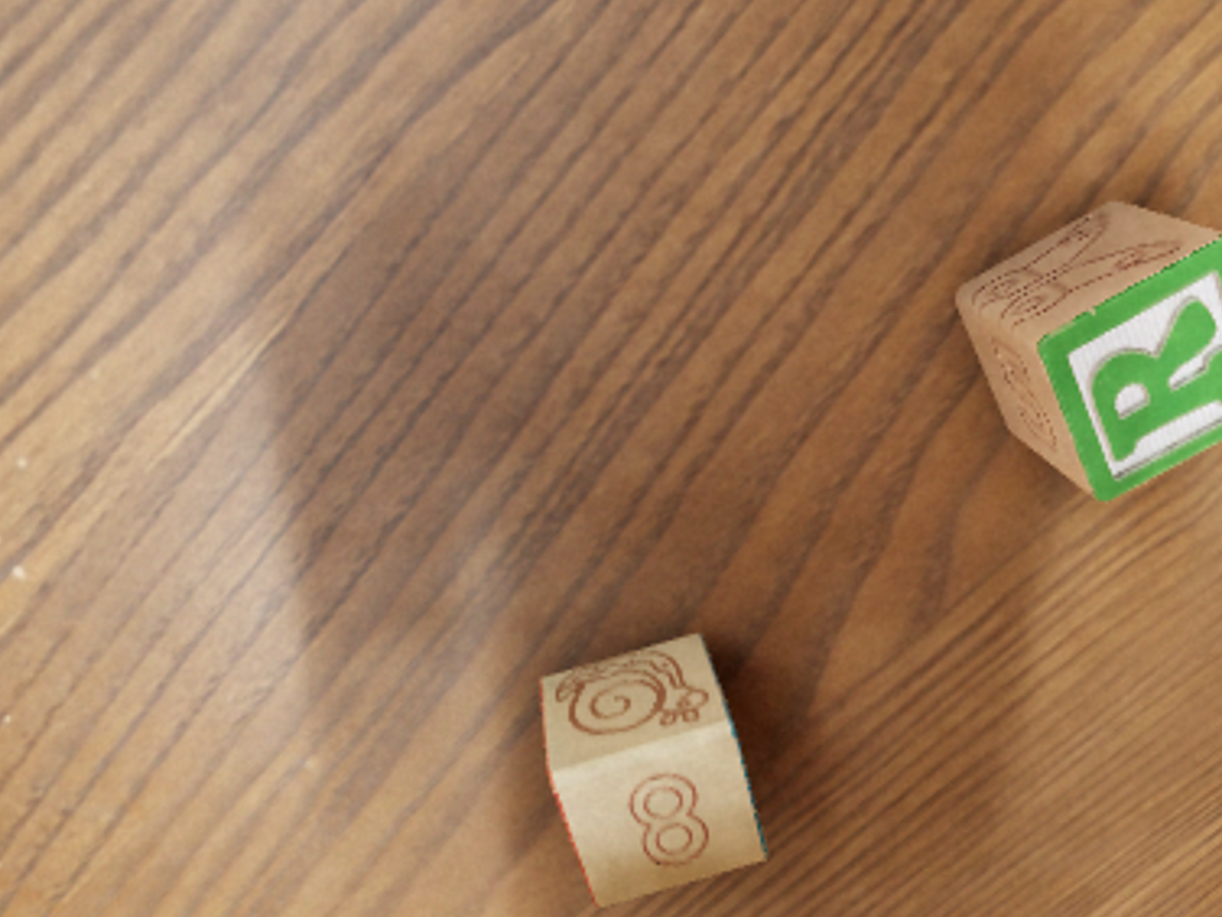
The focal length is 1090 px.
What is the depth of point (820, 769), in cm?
21.6
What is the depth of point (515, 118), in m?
0.16
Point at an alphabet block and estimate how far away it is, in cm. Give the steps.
Position in the image: (625, 782)
Endpoints: (613, 657), (679, 884)
Span in pixels = sqrt((679 - 613)^2 + (884 - 657)^2) = 236 px
Actual span: about 4.0 cm
Distance = focal length * actual span / span in pixels = 1090 * 4.0 / 236 = 18.5 cm
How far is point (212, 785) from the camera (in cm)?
19.9
